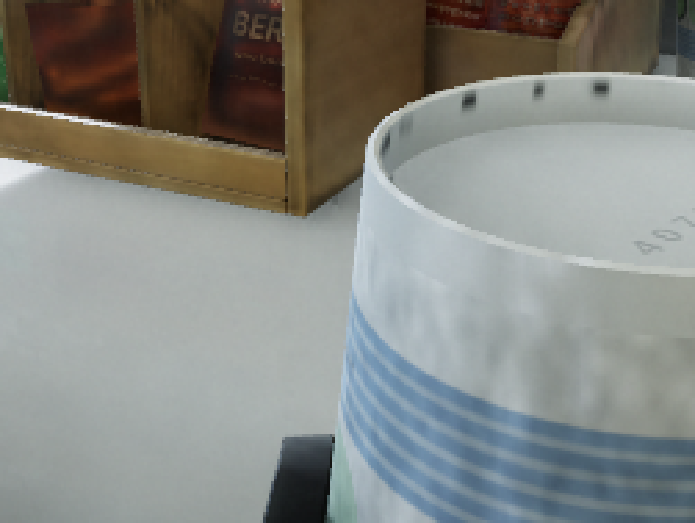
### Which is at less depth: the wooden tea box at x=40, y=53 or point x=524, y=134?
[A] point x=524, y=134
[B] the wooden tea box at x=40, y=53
[A] point x=524, y=134

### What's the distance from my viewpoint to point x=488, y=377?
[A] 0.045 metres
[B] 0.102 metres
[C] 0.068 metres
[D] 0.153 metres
[B] 0.102 metres

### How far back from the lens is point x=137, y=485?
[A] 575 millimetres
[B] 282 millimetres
[B] 282 millimetres

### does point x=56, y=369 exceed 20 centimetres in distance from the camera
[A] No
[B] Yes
[B] Yes

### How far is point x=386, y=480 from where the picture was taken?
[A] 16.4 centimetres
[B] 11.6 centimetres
[B] 11.6 centimetres

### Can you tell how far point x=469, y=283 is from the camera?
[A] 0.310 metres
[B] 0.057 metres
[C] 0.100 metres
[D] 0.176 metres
[C] 0.100 metres

